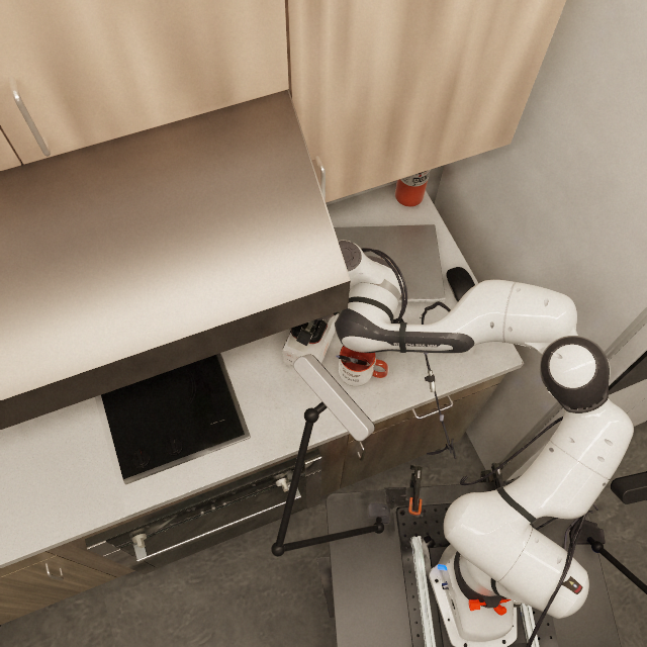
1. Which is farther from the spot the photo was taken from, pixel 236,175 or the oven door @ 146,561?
oven door @ 146,561
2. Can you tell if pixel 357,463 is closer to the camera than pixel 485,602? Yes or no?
no
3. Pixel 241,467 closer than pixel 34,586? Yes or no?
yes
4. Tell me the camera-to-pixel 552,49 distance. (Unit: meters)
1.25
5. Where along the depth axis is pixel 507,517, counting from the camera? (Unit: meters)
1.09
